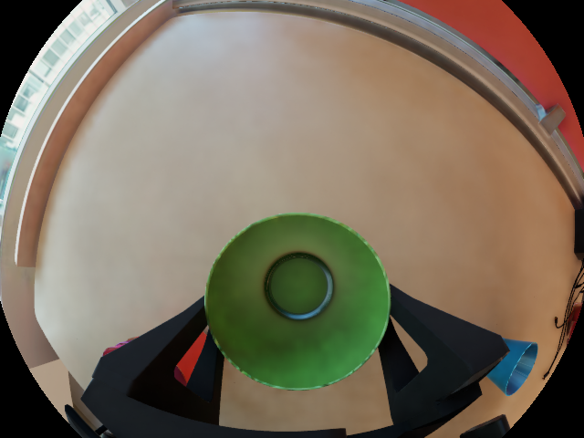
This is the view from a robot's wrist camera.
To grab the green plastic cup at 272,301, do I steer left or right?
left
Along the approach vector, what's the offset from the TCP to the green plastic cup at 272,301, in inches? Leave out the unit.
1.2
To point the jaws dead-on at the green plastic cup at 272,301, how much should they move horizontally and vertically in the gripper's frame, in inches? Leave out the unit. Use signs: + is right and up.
(-0.7, -1.8)
